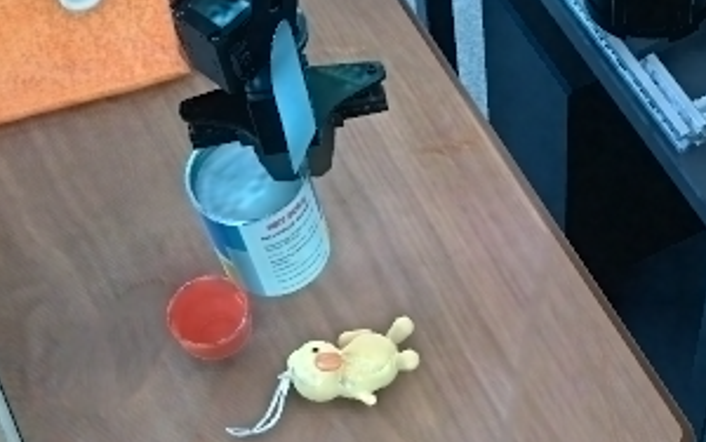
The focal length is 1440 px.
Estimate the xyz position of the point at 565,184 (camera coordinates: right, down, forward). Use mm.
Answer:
(194, -34, 1306)

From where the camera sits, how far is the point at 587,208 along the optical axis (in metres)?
1.344

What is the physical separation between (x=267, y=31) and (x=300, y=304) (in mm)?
259

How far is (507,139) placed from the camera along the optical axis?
142.8 centimetres

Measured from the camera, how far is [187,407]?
825 mm

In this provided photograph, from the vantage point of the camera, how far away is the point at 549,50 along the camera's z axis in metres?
1.222

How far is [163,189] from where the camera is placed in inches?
35.92

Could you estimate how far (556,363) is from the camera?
813mm

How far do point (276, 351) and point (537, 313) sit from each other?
0.504 feet

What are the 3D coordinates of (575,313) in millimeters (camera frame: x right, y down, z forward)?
(129, 54, 829)

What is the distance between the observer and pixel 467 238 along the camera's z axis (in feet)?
2.842

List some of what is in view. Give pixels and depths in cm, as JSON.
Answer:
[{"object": "yellow toy animal", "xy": [363, 353], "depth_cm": 79.7}, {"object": "red bowl", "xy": [201, 323], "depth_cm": 85.0}]

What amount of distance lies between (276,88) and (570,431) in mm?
283

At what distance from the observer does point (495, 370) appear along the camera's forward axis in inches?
32.08
